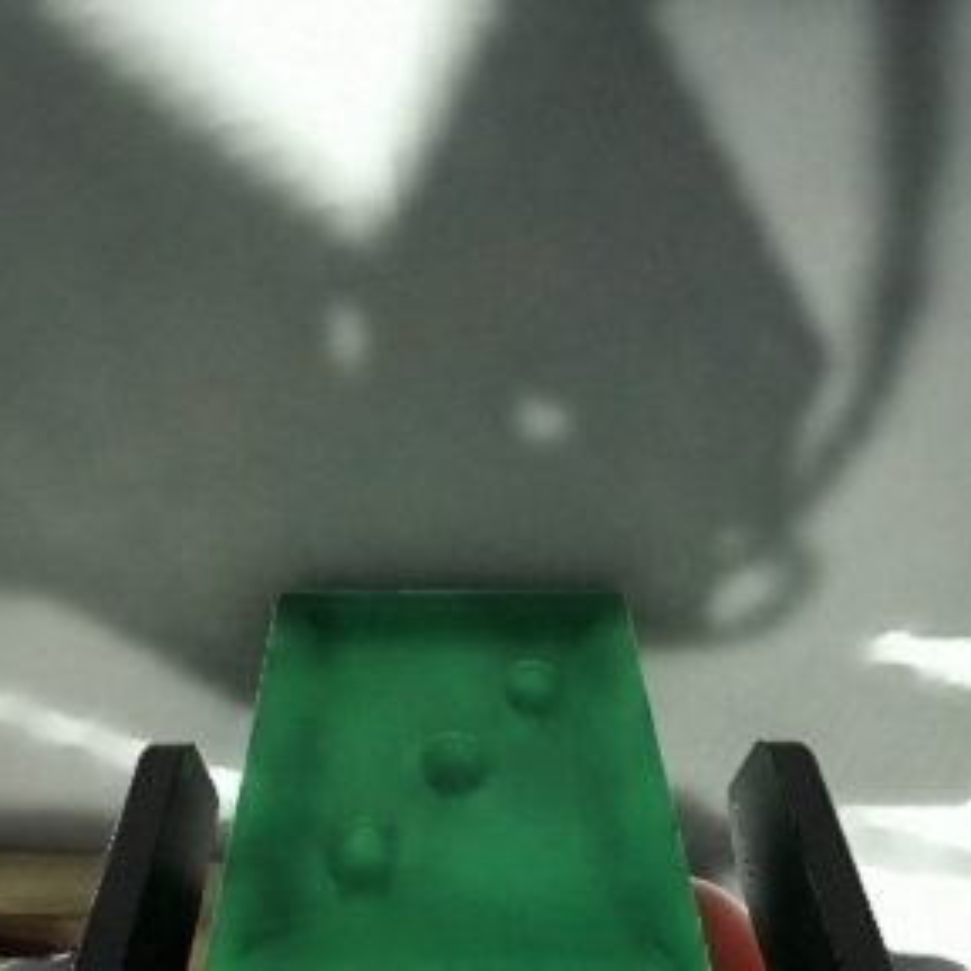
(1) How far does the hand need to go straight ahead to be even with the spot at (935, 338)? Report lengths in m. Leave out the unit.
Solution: 0.009
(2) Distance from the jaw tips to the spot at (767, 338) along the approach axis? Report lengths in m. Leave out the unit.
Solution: 0.009
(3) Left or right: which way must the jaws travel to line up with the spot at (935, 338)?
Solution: right
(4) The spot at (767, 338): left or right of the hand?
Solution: right
